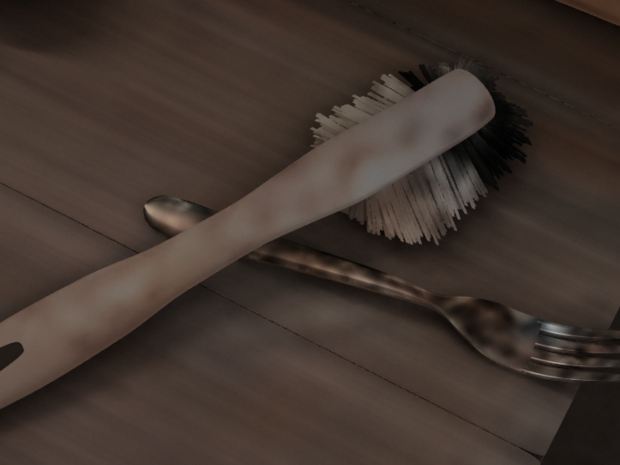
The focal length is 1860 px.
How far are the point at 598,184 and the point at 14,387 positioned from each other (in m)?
0.25

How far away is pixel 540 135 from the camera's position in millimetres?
753

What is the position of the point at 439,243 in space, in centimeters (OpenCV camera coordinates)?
(5.0, 0.4, 71.9)

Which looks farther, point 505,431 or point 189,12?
point 189,12

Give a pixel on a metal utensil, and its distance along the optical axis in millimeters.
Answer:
[505, 330], 697 millimeters

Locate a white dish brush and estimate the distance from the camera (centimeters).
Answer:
(420,181), 70.4 centimeters

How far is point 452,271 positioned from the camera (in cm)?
71.2

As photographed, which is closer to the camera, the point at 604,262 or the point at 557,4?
the point at 604,262

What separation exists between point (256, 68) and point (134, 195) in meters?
0.08

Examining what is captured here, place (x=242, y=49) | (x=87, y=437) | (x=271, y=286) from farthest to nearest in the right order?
(x=242, y=49) → (x=271, y=286) → (x=87, y=437)

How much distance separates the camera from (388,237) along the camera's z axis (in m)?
0.71

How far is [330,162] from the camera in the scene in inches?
27.40

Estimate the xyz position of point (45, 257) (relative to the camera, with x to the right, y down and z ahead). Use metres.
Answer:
(-0.098, 0.009, 0.693)

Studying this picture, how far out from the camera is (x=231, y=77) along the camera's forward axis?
0.75 meters

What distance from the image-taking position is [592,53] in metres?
0.78

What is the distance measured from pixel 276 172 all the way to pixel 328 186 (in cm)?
4.1

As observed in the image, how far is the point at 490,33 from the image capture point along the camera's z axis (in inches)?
30.63

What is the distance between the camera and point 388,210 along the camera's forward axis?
27.59 inches
